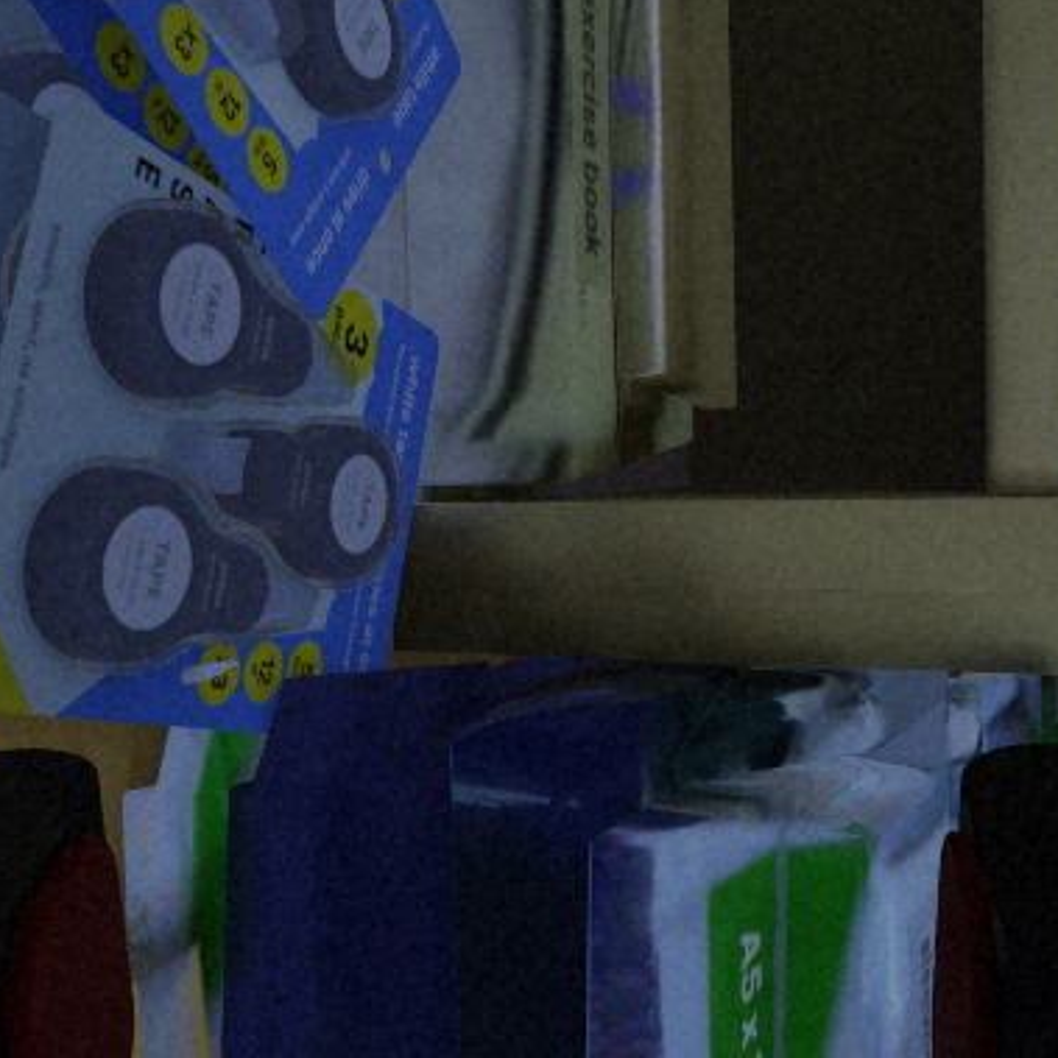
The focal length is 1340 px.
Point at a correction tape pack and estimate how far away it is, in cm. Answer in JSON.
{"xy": [185, 467], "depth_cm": 30.8}
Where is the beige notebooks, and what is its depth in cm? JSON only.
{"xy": [660, 157], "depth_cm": 45.2}
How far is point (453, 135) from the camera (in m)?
0.437
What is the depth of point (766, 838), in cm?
35.1
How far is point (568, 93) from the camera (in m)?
0.423
